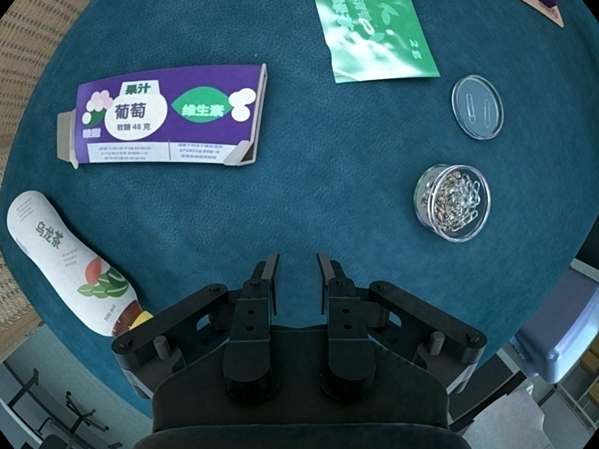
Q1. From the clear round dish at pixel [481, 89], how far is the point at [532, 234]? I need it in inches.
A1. Roughly 6.9 in.

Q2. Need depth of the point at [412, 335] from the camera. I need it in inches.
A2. Roughly 3.3 in.

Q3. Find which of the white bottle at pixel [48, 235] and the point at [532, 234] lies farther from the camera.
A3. The point at [532, 234].

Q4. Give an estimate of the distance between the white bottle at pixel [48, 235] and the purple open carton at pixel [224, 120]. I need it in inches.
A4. Roughly 8.2 in.

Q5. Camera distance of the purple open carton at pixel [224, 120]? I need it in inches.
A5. Roughly 6.2 in.

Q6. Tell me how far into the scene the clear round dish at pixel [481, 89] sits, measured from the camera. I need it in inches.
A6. Roughly 6.5 in.

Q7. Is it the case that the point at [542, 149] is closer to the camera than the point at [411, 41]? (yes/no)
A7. No.

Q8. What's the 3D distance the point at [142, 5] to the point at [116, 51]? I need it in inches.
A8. Roughly 2.1 in.

